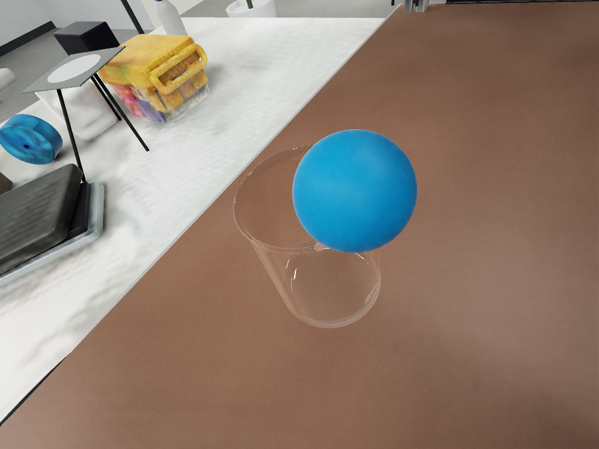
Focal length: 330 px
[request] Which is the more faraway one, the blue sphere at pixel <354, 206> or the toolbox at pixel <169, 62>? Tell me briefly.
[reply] The toolbox is further.
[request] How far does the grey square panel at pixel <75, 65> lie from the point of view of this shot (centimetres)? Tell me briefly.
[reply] Its depth is about 48.1 cm.
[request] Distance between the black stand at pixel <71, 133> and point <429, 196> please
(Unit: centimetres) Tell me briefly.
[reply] About 51.0 cm.
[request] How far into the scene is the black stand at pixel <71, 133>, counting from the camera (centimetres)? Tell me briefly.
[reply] Its depth is about 48.7 cm.
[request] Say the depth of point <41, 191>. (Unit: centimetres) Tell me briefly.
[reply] Roughly 44.0 cm from the viewpoint.
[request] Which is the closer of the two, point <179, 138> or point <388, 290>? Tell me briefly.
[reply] That's point <388, 290>.
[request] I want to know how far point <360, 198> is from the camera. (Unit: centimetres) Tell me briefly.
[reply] I'd say 7.6 cm.
